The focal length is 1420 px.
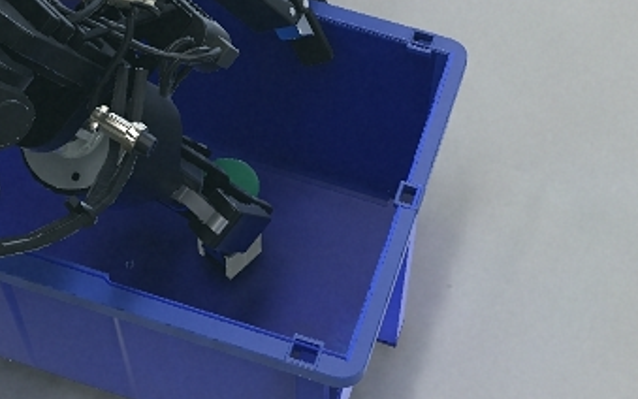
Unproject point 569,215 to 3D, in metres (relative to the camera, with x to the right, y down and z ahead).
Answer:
(0.177, 0.011, 0.995)

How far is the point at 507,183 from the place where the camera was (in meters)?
1.01

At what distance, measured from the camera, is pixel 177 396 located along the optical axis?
851 millimetres

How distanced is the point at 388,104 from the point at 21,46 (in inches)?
12.95

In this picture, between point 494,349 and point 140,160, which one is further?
point 494,349

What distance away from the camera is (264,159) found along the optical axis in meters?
0.99

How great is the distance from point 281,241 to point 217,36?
27.9 cm

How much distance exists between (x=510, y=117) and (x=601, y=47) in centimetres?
10.5

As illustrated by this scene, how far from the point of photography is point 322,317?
0.92 m

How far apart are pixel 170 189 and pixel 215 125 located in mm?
215

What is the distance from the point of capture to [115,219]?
0.96 m

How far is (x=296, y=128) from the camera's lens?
0.96 meters

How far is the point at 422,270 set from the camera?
3.164ft

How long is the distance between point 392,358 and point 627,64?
1.063ft

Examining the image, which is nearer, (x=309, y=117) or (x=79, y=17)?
(x=79, y=17)

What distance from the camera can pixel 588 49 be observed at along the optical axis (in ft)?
3.58

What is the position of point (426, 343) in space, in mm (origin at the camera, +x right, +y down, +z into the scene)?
(71, 95, 929)

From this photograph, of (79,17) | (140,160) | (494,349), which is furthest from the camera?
(494,349)

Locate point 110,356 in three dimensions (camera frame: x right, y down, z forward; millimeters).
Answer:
(-123, 93, 840)

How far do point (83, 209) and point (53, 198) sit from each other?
12.42 inches

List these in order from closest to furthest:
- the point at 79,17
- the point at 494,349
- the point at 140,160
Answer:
the point at 79,17 < the point at 140,160 < the point at 494,349

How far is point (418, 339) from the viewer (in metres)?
0.93
